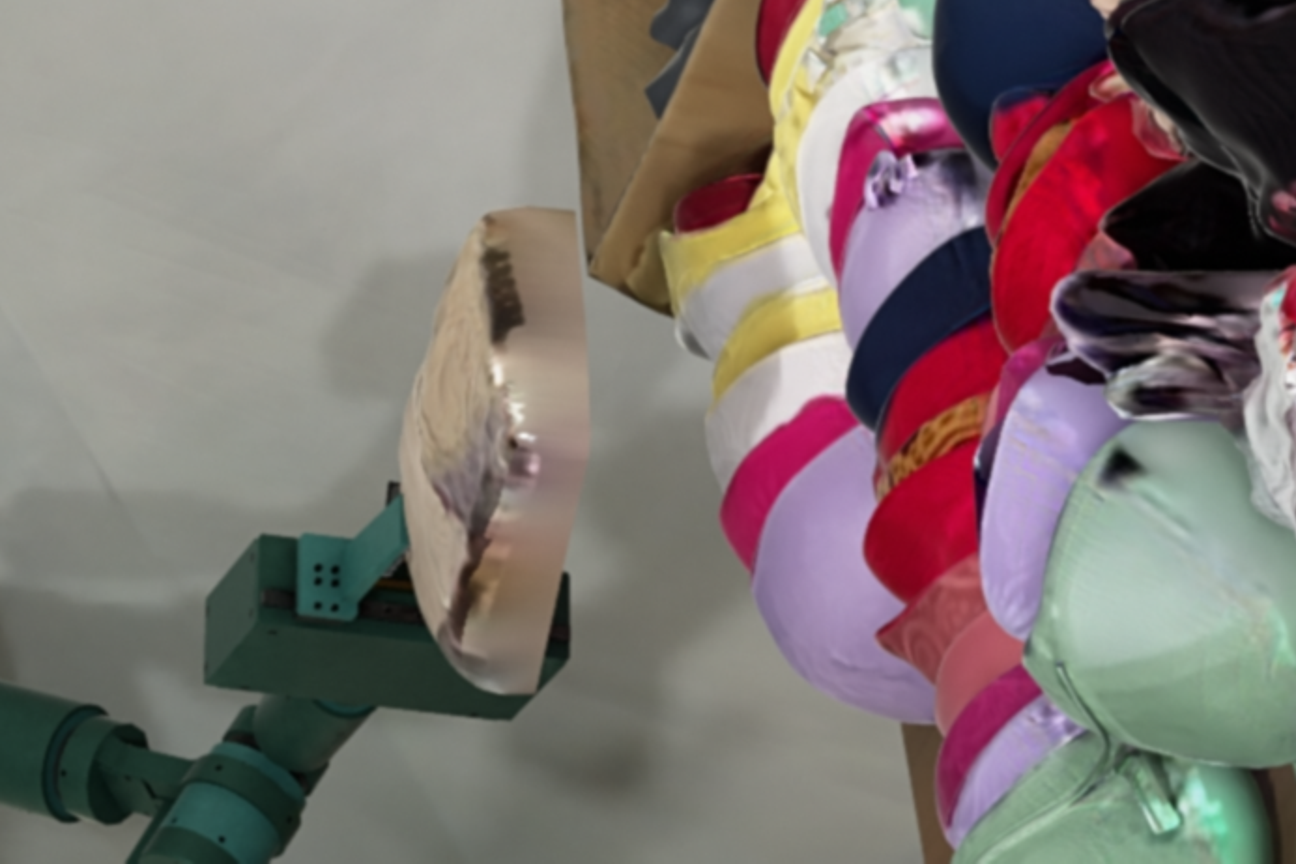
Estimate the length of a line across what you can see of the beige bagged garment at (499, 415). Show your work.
True size ≈ 21.7 cm
Edges: (459, 672), (532, 206)
Size in pixels = √((532 - 459)² + (672 - 206)²) = 472 px
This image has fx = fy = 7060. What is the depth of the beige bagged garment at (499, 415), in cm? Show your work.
Distance from the camera = focal length · true size / size in pixels = 7060 · 21.7 / 472 = 324.6 cm
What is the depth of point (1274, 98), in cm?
275.4
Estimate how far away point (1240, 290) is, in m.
2.803
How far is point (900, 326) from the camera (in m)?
3.077
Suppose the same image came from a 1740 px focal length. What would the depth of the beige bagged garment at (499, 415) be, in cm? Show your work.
Distance from the camera = focal length · true size / size in pixels = 1740 · 21.7 / 472 = 80.0 cm
